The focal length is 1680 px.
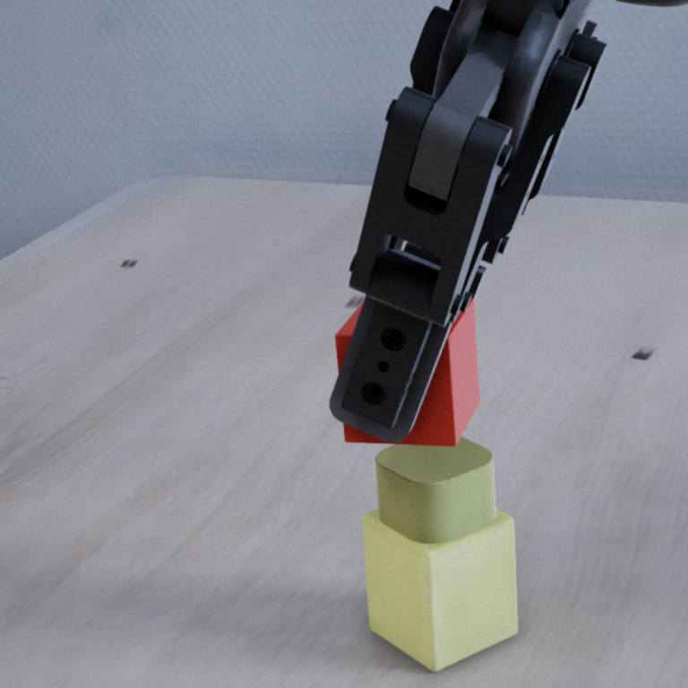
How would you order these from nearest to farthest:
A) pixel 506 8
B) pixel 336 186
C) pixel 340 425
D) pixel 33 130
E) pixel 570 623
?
1. pixel 506 8
2. pixel 570 623
3. pixel 340 425
4. pixel 336 186
5. pixel 33 130

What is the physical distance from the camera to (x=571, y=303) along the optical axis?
2.394 feet

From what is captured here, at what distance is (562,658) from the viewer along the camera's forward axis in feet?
1.519

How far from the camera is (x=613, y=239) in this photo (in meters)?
0.809

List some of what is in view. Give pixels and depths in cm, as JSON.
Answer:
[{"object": "yellow-green hollow block", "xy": [467, 586], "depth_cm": 45.8}]

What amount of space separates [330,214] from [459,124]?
537 millimetres

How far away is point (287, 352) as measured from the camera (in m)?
0.699

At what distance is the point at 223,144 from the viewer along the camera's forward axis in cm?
97.8

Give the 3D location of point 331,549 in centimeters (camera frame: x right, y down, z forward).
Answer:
(-0.4, 6.5, 53.3)

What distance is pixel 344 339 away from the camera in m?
0.429

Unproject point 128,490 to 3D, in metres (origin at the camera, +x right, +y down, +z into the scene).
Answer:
(-0.075, 0.051, 0.585)

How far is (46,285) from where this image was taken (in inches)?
31.77

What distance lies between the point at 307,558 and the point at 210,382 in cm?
16.1

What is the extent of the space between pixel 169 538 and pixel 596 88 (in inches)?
17.09

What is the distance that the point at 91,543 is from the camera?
0.549m

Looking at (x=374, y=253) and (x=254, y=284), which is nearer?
(x=374, y=253)

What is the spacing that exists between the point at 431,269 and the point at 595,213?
478 millimetres

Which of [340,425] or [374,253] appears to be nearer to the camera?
[374,253]
